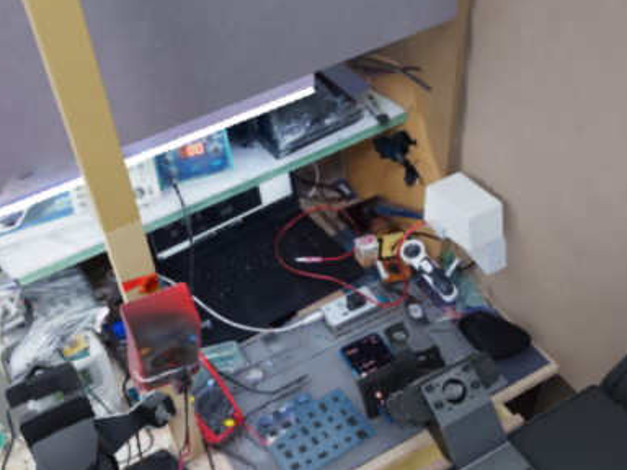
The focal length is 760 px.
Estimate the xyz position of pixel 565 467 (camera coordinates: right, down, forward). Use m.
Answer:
(0.201, 0.187, 0.633)

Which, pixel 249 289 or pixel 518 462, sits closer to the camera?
pixel 518 462

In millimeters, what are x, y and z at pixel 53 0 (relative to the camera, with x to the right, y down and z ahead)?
(-223, -201, 631)

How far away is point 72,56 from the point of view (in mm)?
671

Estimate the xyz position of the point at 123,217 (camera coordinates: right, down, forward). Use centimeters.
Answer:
(-20.8, -1.9, 81.6)

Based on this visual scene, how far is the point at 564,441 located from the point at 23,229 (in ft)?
2.64

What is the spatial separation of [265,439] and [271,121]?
0.51 meters

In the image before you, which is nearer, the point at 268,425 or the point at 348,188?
the point at 268,425

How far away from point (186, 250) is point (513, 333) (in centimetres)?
61.6

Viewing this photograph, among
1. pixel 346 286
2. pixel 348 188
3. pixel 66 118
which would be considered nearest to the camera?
pixel 66 118

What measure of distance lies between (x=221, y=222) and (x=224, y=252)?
0.195ft

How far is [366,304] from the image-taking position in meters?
1.37

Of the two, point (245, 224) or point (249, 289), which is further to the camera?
point (245, 224)

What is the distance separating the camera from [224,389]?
1212 millimetres

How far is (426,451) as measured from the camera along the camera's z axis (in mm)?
1310

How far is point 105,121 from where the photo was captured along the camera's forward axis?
73.1 centimetres

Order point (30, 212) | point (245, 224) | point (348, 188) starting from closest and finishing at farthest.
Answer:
point (30, 212), point (245, 224), point (348, 188)

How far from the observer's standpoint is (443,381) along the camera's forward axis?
63.7cm

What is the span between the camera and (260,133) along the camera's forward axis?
1.25m

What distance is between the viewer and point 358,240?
4.738 feet

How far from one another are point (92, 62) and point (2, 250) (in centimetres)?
53.6

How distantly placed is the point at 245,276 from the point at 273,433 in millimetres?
338

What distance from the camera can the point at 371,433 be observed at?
1.21m
